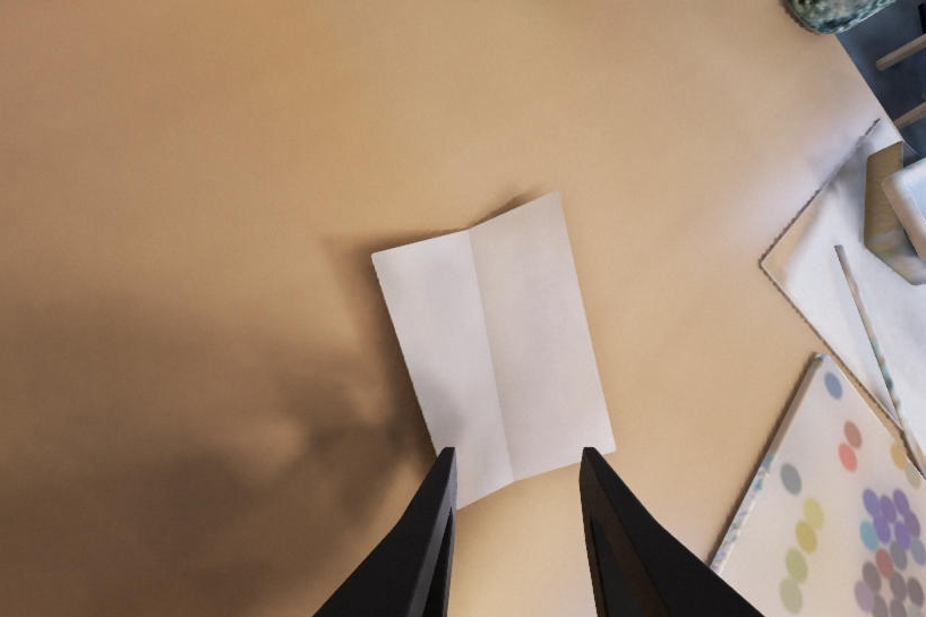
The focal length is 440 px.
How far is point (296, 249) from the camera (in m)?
0.141
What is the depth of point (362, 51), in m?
0.165
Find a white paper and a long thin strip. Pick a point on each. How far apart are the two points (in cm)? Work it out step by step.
White paper: pixel (506, 301), depth ≈ 16.2 cm
Long thin strip: pixel (841, 256), depth ≈ 26.4 cm
Difference in the image plane ≈ 20.5 cm
Depth difference = 26.4 − 16.2 = 10.2 cm
Straight-line distance = √(difference in the image plane² + depth difference²) = √(20.5² + 10.2²) = 22.9 cm
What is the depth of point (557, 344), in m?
0.163
